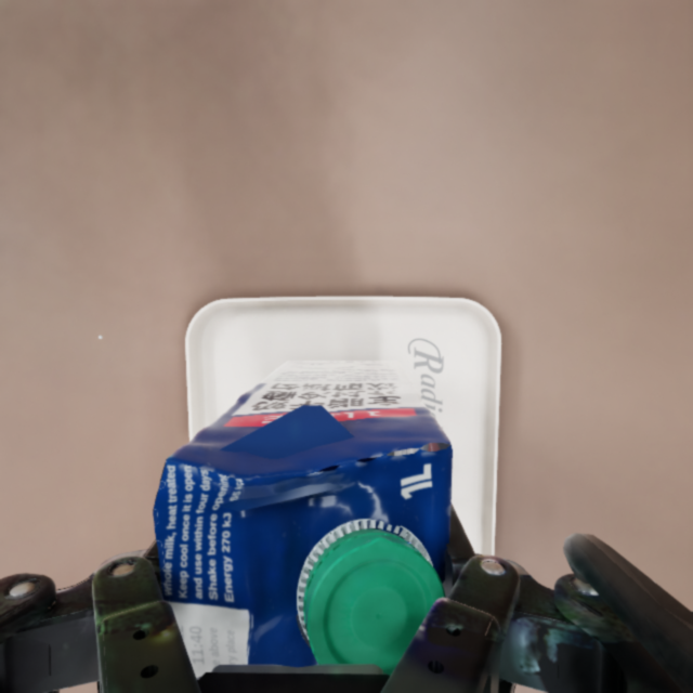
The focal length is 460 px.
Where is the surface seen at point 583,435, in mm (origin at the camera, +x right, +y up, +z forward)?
(177, -67, 348)

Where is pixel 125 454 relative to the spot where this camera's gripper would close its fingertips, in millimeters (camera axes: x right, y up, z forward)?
(-159, -22, 194)

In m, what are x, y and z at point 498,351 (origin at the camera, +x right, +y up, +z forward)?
(0.107, -0.003, 0.325)

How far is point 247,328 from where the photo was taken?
336mm

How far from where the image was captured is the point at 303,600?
0.11m

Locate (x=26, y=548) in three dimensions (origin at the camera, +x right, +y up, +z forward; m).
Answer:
(-0.247, -0.156, 0.358)

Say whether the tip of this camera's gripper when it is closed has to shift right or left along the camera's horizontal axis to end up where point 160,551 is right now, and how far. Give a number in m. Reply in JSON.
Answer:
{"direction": "left", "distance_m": 0.035}

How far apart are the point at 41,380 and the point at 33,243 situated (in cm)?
10.0

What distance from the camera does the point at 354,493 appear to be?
112 millimetres

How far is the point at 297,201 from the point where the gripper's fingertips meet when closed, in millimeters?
239

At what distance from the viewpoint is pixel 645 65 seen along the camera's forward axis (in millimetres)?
320

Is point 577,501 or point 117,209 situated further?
point 577,501

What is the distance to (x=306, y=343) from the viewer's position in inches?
13.29

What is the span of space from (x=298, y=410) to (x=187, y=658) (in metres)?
0.07

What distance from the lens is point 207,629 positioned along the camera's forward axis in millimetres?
104

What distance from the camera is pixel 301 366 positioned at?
10.72 inches

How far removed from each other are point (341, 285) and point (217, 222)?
0.10 m

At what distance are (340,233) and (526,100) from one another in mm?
158

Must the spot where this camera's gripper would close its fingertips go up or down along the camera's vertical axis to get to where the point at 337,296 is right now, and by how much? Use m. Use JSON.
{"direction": "up", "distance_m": 0.095}

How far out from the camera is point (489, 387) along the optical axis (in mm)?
335

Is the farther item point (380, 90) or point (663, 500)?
point (663, 500)

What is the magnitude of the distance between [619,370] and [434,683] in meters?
0.34

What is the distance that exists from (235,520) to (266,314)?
241 mm

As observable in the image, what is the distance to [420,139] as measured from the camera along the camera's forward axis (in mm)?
325
